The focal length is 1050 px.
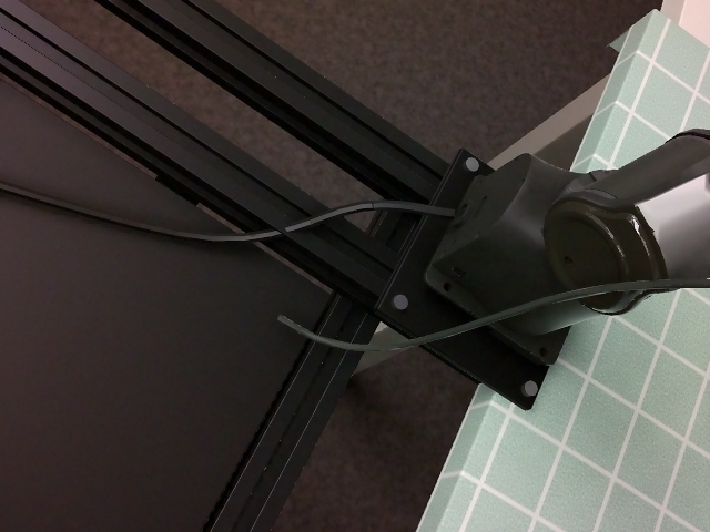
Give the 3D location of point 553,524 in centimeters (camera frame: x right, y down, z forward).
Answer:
(11.5, 15.1, 61.0)

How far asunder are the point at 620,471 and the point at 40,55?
41.5 centimetres

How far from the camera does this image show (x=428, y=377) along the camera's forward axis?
1.444m

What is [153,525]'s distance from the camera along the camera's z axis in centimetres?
55.1

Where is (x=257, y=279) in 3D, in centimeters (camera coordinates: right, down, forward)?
(-5.6, 0.8, 60.9)

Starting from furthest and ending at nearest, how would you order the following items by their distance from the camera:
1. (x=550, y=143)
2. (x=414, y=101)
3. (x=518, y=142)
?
(x=414, y=101), (x=518, y=142), (x=550, y=143)

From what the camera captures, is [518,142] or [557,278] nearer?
[557,278]

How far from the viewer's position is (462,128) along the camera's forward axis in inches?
61.99

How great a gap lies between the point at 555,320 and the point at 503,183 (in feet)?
0.265

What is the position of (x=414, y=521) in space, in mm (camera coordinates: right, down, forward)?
(78, 337, 1380)

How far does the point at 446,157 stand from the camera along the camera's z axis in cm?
155.0

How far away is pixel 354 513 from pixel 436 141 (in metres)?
0.556

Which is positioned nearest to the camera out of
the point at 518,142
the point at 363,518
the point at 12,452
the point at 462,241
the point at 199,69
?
the point at 12,452

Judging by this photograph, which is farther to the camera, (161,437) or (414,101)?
(414,101)

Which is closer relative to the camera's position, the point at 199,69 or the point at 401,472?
the point at 199,69

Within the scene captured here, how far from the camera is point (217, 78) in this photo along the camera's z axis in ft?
2.074

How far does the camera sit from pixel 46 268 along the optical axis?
566 millimetres

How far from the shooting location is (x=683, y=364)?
67.5cm

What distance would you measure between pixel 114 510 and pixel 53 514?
0.101ft

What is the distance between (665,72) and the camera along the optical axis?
736 mm

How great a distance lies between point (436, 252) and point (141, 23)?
22.1 cm

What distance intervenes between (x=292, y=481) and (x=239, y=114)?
36.32 inches

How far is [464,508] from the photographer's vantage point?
23.30 inches
